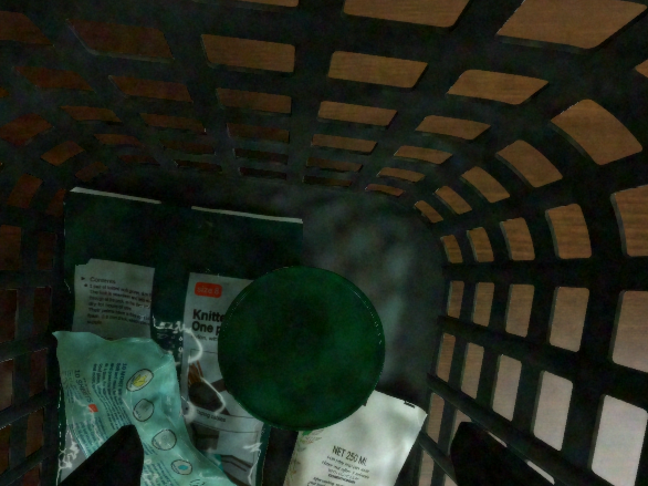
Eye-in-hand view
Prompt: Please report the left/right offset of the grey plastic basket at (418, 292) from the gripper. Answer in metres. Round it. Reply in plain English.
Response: With respect to the gripper tips, the lateral displacement of the grey plastic basket at (418, 292) is 0.08 m right.

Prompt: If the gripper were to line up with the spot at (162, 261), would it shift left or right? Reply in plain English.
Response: From the hand's current position, the spot at (162, 261) is to the left.

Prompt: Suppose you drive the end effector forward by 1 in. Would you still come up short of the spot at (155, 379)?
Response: Yep.

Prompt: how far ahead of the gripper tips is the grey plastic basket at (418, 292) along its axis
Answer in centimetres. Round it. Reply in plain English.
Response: Looking down the gripper's axis, the fingertips are behind the grey plastic basket at (418, 292) by 12 cm.

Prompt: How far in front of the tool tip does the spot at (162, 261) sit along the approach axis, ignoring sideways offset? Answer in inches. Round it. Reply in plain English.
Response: In the gripper's forward direction, the gap from the tips to the spot at (162, 261) measures 5 in.

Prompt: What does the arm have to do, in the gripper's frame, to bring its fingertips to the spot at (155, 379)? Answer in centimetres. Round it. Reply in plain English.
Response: In the end effector's own frame, reaching the spot at (155, 379) takes a move of 7 cm left, 4 cm down and 6 cm forward.

